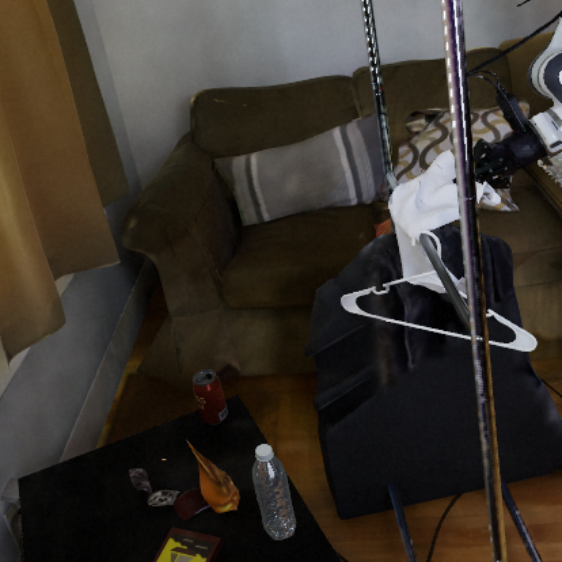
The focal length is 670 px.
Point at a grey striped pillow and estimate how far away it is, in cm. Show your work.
Location: (308, 177)
Edge pixels: (296, 142), (316, 208)
Size in pixels = sqrt((316 - 296)**2 + (208 - 142)**2) = 69 px
True size ~ 27.0 cm
Depth = focal length * true size / size in pixels = 670 * 27.0 / 69 = 262.2 cm
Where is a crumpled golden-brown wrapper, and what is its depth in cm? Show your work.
Location: (217, 492)
Edge pixels: (197, 452), (230, 510)
Size in pixels = sqrt((230 - 197)**2 + (510 - 452)**2) = 67 px
True size ~ 12.6 cm
Depth = focal length * true size / size in pixels = 670 * 12.6 / 67 = 126.0 cm
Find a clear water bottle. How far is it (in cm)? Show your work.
Location: (268, 474)
Edge pixels: (256, 495), (288, 488)
Size in pixels = sqrt((288 - 256)**2 + (495 - 488)**2) = 33 px
True size ~ 5.9 cm
Depth = focal length * true size / size in pixels = 670 * 5.9 / 33 = 119.8 cm
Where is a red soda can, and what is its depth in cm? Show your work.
Location: (204, 390)
Edge pixels: (202, 370), (217, 423)
Size in pixels = sqrt((217 - 202)**2 + (423 - 370)**2) = 55 px
True size ~ 12.6 cm
Depth = focal length * true size / size in pixels = 670 * 12.6 / 55 = 153.5 cm
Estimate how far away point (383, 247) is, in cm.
154.7
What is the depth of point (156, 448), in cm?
154.6
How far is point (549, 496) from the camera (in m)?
1.714
